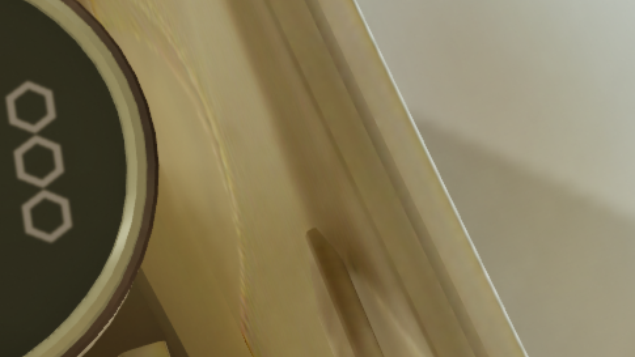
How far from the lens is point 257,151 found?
52.2cm

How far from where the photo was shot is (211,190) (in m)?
0.55

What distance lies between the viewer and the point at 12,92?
50.9 cm

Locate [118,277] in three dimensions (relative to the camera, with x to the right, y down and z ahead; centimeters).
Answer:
(-2.7, 1.3, 50.5)

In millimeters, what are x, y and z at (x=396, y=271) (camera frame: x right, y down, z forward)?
(10, 12, 484)

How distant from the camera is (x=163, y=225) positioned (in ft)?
1.89

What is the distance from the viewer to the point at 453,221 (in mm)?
485

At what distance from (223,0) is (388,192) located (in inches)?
1.61

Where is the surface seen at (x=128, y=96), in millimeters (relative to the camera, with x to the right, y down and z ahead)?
(-25, -11, 510)

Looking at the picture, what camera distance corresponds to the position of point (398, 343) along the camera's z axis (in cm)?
49.4

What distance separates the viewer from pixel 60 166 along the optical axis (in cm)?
50.8

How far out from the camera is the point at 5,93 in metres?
0.51

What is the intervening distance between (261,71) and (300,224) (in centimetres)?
2.4

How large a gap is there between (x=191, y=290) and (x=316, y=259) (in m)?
0.07

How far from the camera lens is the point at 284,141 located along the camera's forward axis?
508 mm
